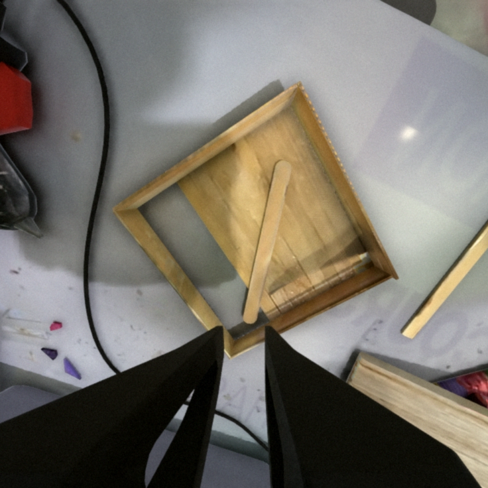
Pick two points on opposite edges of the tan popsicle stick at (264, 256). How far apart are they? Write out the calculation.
Real span ≈ 10.1 cm
Opposite edges: (250, 323), (285, 160)
Apparent span = sqrt((285 - 250)^2 + (323 - 160)^2) = 167 px
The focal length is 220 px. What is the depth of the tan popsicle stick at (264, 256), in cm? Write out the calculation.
Depth = focal length * real span / apparent span = 220 * 10.1 / 167 = 13.3 cm
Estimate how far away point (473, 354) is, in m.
0.16
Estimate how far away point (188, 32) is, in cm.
10.8
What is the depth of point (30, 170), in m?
0.13
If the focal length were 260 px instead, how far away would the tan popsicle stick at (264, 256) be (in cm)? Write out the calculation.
Depth = focal length * real span / apparent span = 260 * 10.1 / 167 = 15.7 cm
